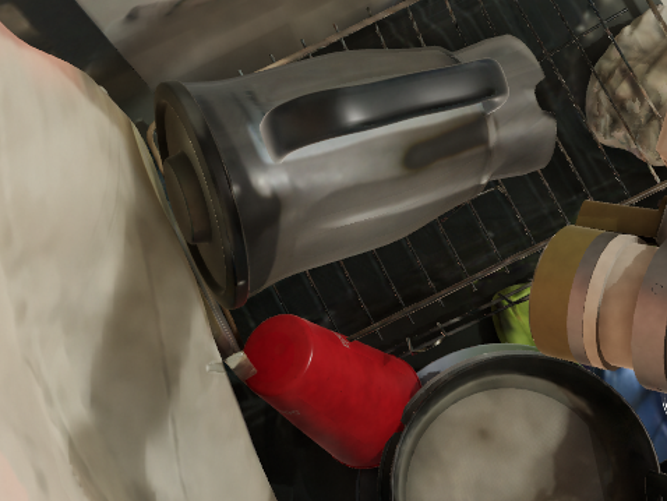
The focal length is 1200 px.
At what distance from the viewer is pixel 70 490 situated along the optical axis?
629 mm

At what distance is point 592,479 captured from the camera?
903 mm

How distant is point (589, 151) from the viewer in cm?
104.4

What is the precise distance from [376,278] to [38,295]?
1.390ft

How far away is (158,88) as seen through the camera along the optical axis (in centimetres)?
84.7

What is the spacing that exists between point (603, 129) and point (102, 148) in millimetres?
450

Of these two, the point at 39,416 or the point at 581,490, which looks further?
the point at 581,490

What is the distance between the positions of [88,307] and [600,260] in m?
0.372

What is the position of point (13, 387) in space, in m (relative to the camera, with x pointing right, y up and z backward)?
(-0.162, -0.069, -0.623)

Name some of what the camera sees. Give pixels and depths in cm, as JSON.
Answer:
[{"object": "grey blender jar", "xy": [395, 136], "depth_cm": 82.0}, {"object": "red plastic cup", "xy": [357, 416], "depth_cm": 89.2}, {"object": "frying pan", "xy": [563, 477], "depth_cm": 90.6}]

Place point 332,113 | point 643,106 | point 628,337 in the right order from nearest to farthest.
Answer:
point 628,337, point 332,113, point 643,106

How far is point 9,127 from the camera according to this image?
667mm

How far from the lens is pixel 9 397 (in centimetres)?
61.2

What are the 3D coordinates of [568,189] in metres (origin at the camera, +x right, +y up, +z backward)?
(0.205, 0.054, -1.040)

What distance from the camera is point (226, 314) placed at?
3.003 feet

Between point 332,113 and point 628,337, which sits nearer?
point 628,337

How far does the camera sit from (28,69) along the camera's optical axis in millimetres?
705

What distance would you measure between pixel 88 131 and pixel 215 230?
11.7 centimetres
